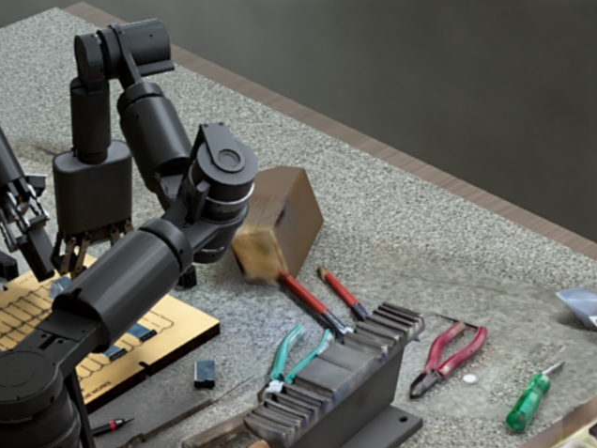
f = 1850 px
**Check if the surface at [318, 386] is closer to camera than the red handled end nippers at [309, 301]. Return a boolean.**
True

**The dark grooved metal block at [350, 380] — depth?**
Approximately 2.04 metres

**What is the depth value of the thin file at [127, 446]?**
Approximately 2.13 metres

**I'm trying to figure out if the surface at [373, 19] or the green screwdriver at [522, 419] is closer to the camera. Which?**
The green screwdriver at [522, 419]

**Guess how far the red handled side cutters at [437, 346] is from the lens.**
Approximately 2.26 metres

